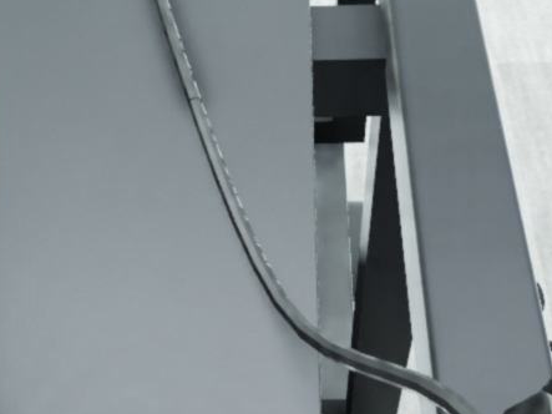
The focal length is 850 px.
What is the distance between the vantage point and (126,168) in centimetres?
36.6

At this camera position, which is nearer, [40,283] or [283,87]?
[40,283]

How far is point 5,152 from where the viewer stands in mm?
374

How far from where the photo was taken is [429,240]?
311 mm

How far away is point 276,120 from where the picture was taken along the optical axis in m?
0.38

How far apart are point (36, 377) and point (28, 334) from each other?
0.02 m

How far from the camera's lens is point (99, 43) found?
0.41 m

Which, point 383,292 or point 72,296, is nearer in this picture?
point 72,296

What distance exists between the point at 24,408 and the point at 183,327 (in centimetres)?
6.4

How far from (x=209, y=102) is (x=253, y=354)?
130 mm

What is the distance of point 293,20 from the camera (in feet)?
1.38

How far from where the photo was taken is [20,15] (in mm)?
430

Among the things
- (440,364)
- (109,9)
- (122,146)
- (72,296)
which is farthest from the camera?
(109,9)

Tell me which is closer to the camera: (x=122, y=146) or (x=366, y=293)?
(x=122, y=146)

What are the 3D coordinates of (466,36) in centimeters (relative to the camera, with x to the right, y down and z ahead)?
(8.4, -7.5, 37.5)

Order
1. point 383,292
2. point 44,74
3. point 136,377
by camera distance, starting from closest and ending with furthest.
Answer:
point 136,377, point 44,74, point 383,292

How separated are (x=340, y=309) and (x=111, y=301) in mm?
610

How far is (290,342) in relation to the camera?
31.3 centimetres

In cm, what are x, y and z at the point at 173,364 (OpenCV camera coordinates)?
(-3.7, 5.8, 30.9)

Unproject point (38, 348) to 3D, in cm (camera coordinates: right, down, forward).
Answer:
(-8.9, 5.3, 31.4)

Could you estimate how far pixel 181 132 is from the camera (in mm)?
378

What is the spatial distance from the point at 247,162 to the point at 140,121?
55 millimetres

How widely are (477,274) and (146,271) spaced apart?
12.6cm
